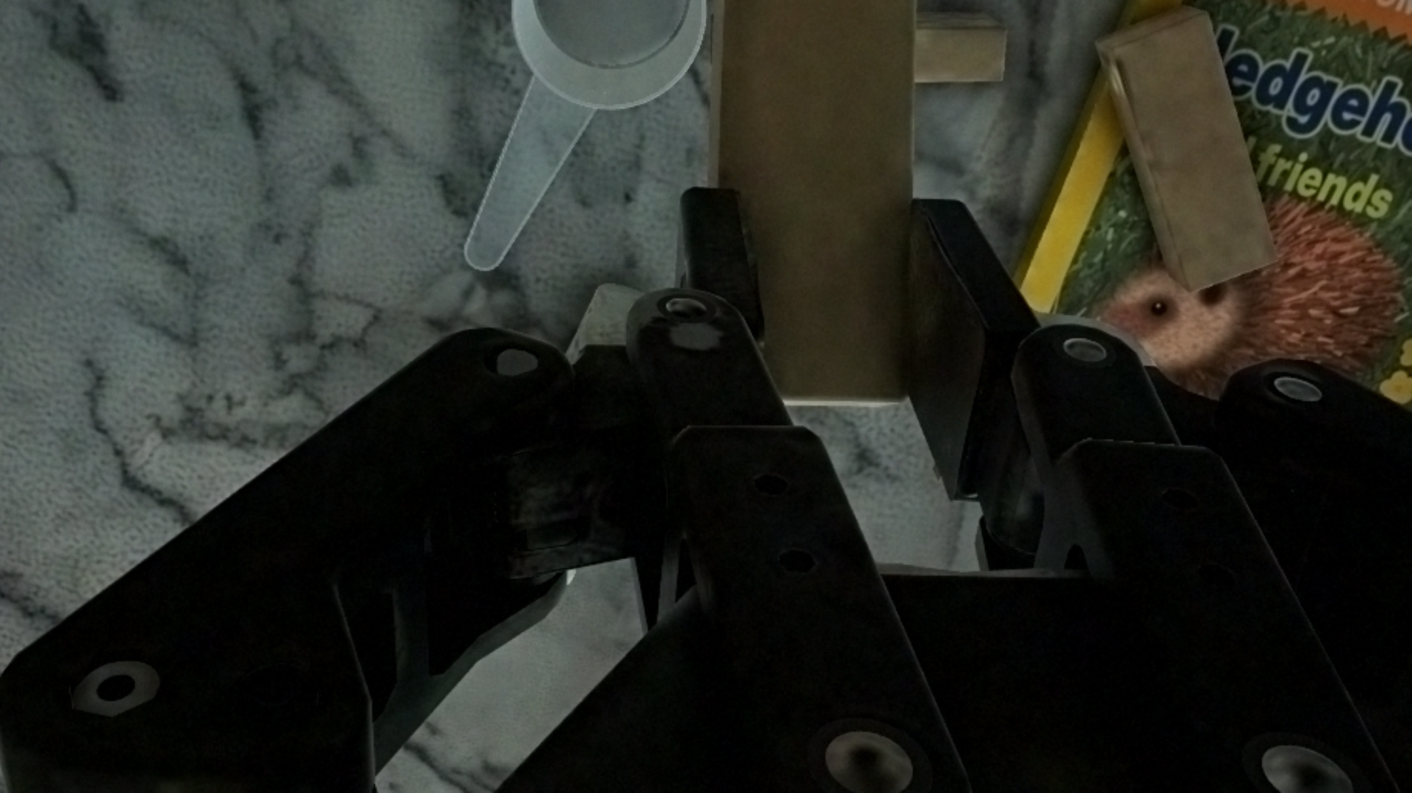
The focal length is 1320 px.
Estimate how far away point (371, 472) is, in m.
0.10
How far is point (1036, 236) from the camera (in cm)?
38.2
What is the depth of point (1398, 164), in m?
0.37
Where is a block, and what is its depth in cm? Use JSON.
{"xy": [850, 121], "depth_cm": 16.9}
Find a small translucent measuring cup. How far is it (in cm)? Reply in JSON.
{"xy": [630, 19], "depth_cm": 36.3}
